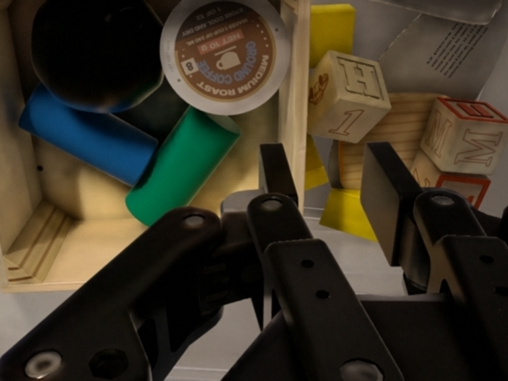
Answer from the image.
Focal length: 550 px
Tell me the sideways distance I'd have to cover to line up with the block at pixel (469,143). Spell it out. right by nine centimetres
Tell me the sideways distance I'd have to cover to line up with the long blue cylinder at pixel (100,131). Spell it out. left by nine centimetres
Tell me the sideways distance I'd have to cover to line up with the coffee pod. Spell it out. left by two centimetres
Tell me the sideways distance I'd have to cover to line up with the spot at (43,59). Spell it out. left by ten centimetres
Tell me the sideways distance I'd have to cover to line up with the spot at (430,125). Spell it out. right by eight centimetres
